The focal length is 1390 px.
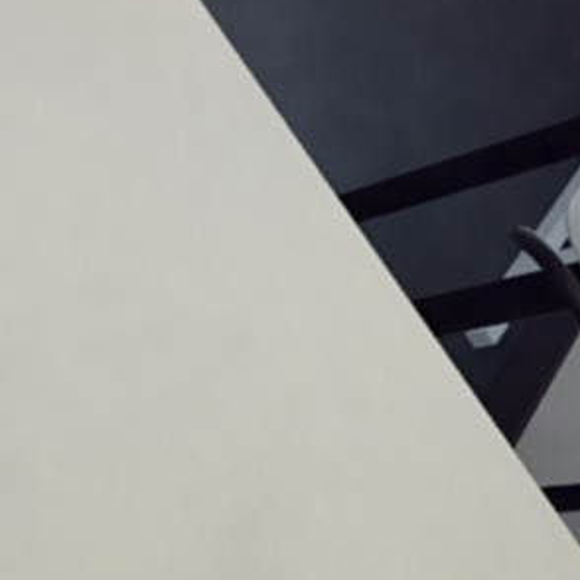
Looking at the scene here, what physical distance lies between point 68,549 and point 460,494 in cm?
10.2

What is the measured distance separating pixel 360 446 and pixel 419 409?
0.020 metres

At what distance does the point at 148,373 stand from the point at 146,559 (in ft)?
0.111

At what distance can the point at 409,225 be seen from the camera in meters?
1.475

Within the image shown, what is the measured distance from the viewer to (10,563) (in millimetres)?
227

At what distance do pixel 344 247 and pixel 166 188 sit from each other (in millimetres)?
47

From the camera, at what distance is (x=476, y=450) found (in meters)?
0.310

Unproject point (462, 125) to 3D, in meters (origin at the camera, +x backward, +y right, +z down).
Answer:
(-1.562, 0.191, -0.182)

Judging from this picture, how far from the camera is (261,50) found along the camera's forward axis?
137.4 centimetres

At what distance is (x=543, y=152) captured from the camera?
3.081 feet

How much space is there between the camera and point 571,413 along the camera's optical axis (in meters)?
1.396

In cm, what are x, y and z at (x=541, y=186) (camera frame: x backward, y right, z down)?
(-164.0, 29.2, -12.0)

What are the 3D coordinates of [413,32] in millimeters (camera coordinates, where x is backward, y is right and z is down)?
(-1533, 133, -279)

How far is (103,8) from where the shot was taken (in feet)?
0.858

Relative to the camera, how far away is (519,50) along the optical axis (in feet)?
5.434

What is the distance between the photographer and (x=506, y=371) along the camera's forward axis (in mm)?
1518

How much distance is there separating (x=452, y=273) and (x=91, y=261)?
127.6 cm

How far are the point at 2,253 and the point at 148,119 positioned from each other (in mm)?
44
